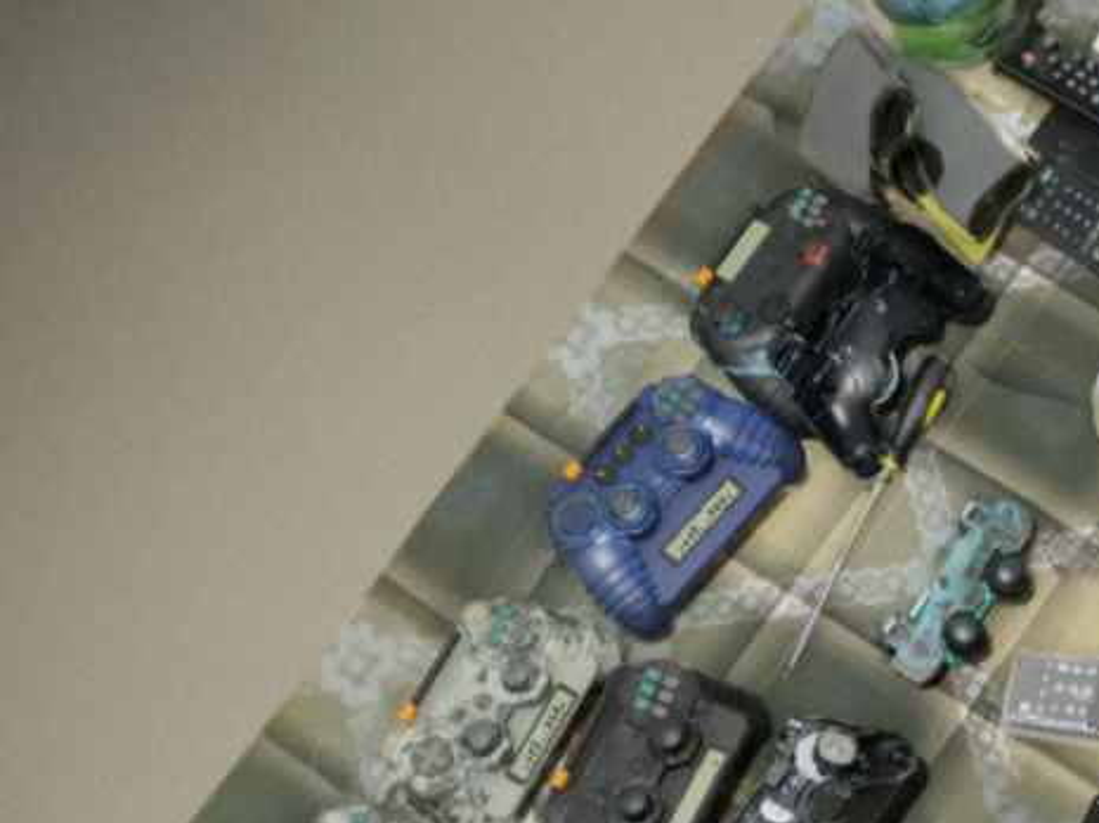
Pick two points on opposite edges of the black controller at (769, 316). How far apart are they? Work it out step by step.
Actual span ≈ 14.4 cm
Opposite edges: (740, 394), (819, 187)
Span in pixels = √((819 - 740)² + (394 - 187)²) = 222 px
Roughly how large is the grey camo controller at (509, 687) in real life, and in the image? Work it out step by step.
Actual span ≈ 14.8 cm
Opposite edges: (435, 818), (554, 610)
Span in pixels = √((554 - 435)² + (818 - 610)²) = 240 px
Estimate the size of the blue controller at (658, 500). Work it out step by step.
Actual span ≈ 15.4 cm
Opposite edges: (584, 585), (746, 402)
Span in pixels = √((746 - 584)² + (585 - 402)²) = 244 px
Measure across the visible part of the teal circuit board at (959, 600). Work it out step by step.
Actual span ≈ 13.0 cm
Opposite edges: (908, 678), (1022, 508)
Span in pixels = √((1022 - 908)² + (678 - 508)²) = 205 px
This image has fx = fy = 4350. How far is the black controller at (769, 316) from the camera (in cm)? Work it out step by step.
Distance from the camera = focal length × actual span / span in pixels = 4350 × 14.4 / 222 = 282.2 cm
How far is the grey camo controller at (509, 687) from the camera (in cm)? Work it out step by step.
Distance from the camera = focal length × actual span / span in pixels = 4350 × 14.8 / 240 = 268.2 cm
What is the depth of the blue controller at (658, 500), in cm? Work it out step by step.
Distance from the camera = focal length × actual span / span in pixels = 4350 × 15.4 / 244 = 274.5 cm
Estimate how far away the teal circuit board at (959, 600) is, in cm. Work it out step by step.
Distance from the camera = focal length × actual span / span in pixels = 4350 × 13.0 / 205 = 275.9 cm
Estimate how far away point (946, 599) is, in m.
2.695
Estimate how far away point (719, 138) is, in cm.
282.3
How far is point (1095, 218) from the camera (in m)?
2.774
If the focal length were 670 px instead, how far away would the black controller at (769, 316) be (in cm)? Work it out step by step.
Distance from the camera = focal length × actual span / span in pixels = 670 × 14.4 / 222 = 43.5 cm
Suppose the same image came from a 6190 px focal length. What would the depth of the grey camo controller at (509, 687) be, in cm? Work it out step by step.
Distance from the camera = focal length × actual span / span in pixels = 6190 × 14.8 / 240 = 381.7 cm
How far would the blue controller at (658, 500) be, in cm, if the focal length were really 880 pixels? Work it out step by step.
Distance from the camera = focal length × actual span / span in pixels = 880 × 15.4 / 244 = 55.5 cm
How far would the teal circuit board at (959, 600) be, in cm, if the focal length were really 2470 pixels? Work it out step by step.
Distance from the camera = focal length × actual span / span in pixels = 2470 × 13.0 / 205 = 156.6 cm
